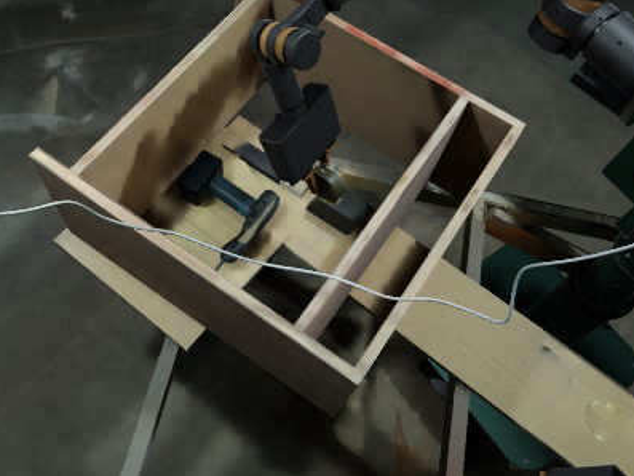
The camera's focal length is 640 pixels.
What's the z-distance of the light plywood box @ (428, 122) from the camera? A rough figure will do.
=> 1.22 meters.
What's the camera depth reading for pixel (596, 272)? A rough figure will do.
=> 1.35 meters.
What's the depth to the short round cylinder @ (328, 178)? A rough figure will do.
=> 1.05 meters.
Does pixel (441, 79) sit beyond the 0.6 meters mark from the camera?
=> Yes.
